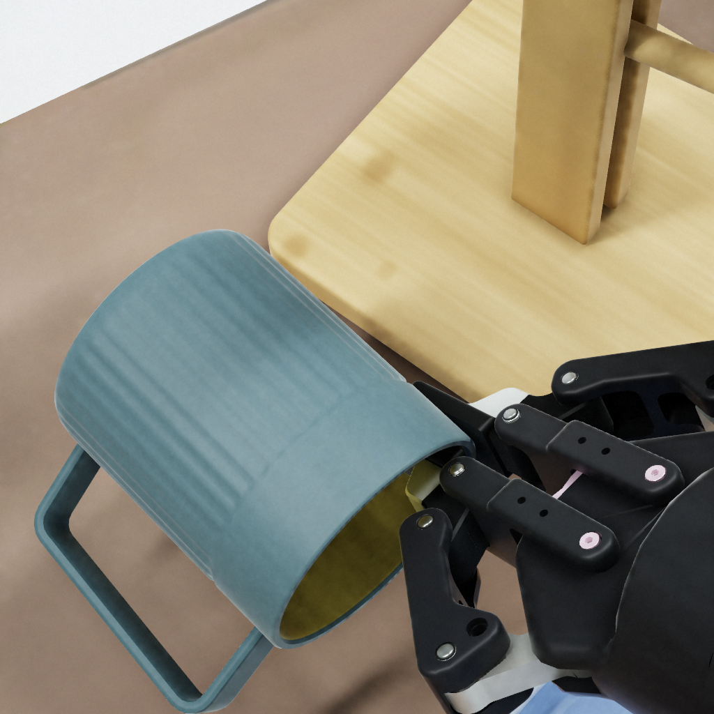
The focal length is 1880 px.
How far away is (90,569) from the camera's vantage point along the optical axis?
56.8 centimetres

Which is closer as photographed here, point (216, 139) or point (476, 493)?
point (476, 493)

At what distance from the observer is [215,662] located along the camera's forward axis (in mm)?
607

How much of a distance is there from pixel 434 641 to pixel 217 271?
0.417ft

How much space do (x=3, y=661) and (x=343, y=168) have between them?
20.6cm

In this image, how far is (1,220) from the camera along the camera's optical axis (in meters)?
0.682

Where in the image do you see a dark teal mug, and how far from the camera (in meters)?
(199, 422), 0.516 meters

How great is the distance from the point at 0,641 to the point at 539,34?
0.259 m

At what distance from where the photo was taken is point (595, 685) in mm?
469

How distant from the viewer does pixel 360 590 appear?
569mm

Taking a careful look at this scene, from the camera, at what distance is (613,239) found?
0.650 metres

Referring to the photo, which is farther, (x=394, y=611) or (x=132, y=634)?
(x=394, y=611)

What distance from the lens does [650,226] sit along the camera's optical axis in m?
0.652

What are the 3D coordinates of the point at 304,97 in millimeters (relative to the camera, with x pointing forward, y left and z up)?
(699, 20, 96)

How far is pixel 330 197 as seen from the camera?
0.662 m

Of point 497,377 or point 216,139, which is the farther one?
point 216,139

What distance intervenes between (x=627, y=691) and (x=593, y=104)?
199 mm

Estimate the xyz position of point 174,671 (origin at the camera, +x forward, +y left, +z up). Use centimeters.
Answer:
(55.6, 5.4, -9.3)
